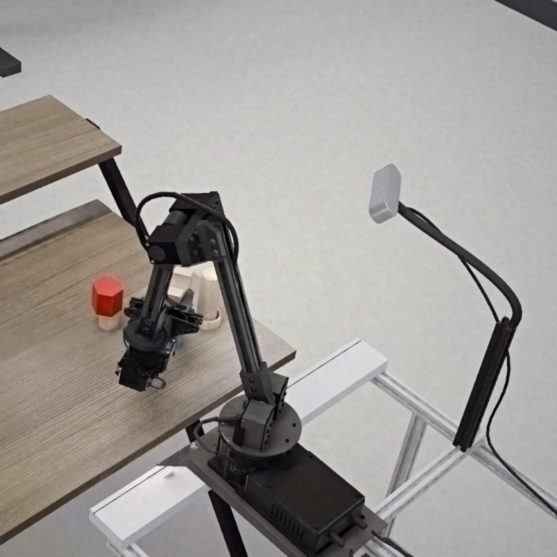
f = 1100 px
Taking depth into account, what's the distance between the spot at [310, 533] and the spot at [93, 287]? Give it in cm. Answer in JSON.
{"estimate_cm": 47}
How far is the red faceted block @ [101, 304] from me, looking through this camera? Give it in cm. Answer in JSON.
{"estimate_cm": 152}
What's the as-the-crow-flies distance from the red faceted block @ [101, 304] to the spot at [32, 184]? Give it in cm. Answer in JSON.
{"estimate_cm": 21}
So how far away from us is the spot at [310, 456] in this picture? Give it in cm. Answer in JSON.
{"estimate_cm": 137}
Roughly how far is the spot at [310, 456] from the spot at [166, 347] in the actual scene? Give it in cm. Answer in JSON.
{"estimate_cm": 22}
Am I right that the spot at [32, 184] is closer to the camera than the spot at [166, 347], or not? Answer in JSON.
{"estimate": false}
